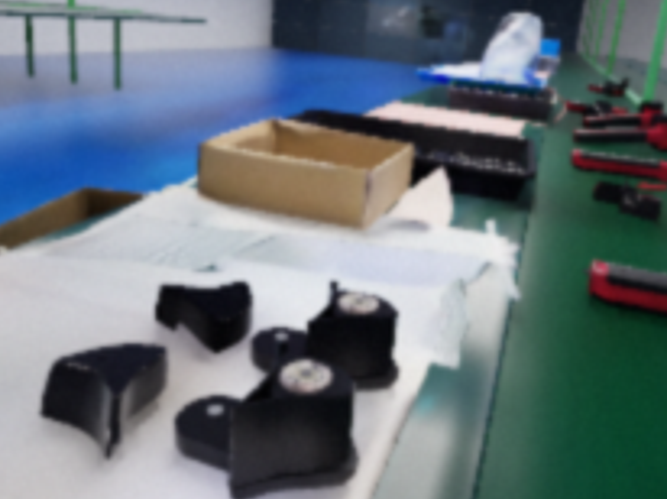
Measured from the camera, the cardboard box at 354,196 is 690 millimetres away.
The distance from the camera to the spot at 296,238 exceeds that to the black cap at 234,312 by 226 millimetres.
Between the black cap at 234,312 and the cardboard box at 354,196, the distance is 280 millimetres.
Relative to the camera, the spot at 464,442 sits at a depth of 382 millimetres.
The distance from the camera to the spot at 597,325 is 561 millimetres.
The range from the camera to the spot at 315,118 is 1190 millimetres.
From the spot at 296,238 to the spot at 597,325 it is 322 millimetres.
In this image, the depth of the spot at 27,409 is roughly 391 millimetres.
